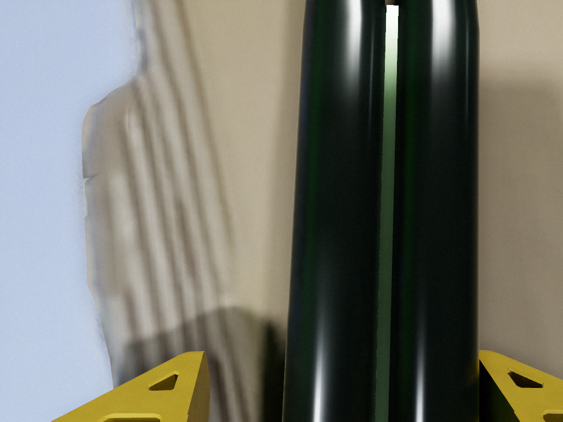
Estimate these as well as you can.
From where the picture was taken, point <161, 0> is about 0.137 metres away.
Subtracting the depth of point <298, 260> from that of point <502, 129> gives 0.035 metres.
Relative to the camera, point <423, 242> sits at a depth of 0.092 metres.
Point <75, 287> is at a depth of 0.136 metres.
